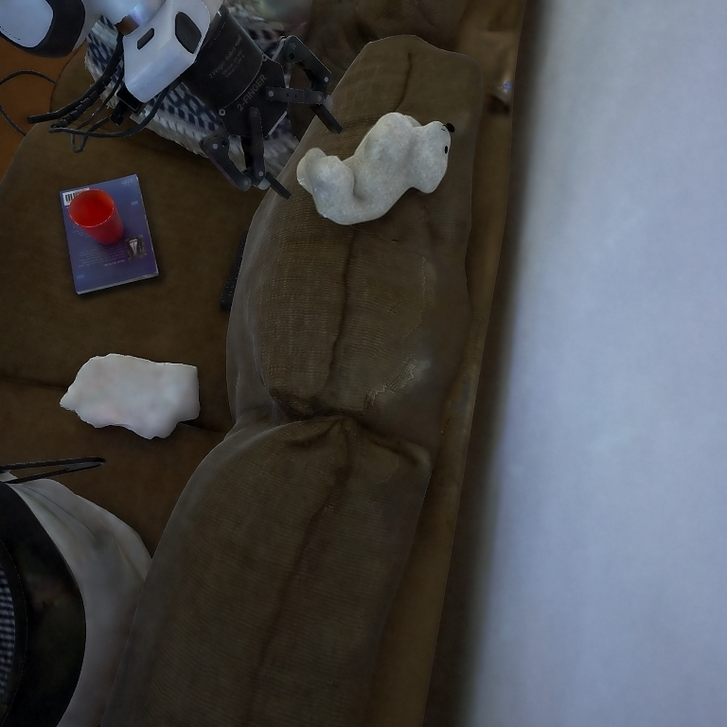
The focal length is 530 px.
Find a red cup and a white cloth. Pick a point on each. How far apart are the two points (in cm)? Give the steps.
Red cup: at (102, 210), depth: about 102.2 cm
White cloth: at (163, 386), depth: about 93.4 cm
Gap across the image: about 36.6 cm
Depth gap = 102.2 - 93.4 = 8.8 cm
Straight-line distance = sqrt(gap across the image^2 + depth gap^2) = sqrt(36.6^2 + 8.8^2) = 37.6 cm
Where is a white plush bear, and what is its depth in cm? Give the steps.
Pixel: (398, 149)
Edges: (312, 197), (449, 135)
Size in pixels = sqrt((449 - 312)^2 + (197 - 135)^2) = 150 px
Real size: about 16.7 cm
Depth = focal length * real size / size in pixels = 530 * 16.7 / 150 = 59.0 cm
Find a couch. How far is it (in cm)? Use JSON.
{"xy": [291, 588], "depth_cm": 49.5}
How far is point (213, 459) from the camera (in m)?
0.662
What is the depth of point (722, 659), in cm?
19.2
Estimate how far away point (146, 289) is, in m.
1.023
